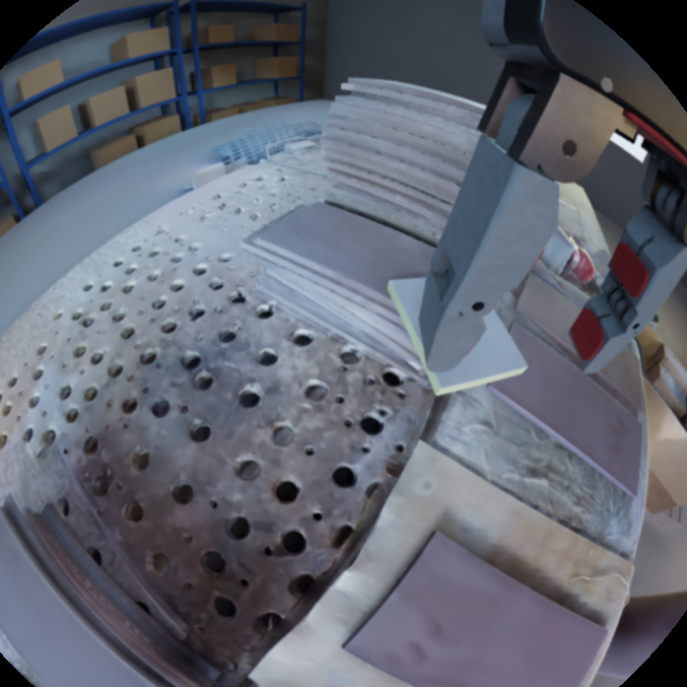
the flat rectangular tile at pixel (443, 610) compared to the stacked flat tile at pixel (360, 157), nearer: The flat rectangular tile.
point (261, 678) camera depth: 4.7 in.
front-most of point (449, 306), point (137, 185): Point (449, 306).
more remote of point (537, 618) and point (481, 287): Point (537, 618).
point (419, 661) camera depth: 5.2 in.
point (643, 247) distance from viewpoint: 4.0 in.
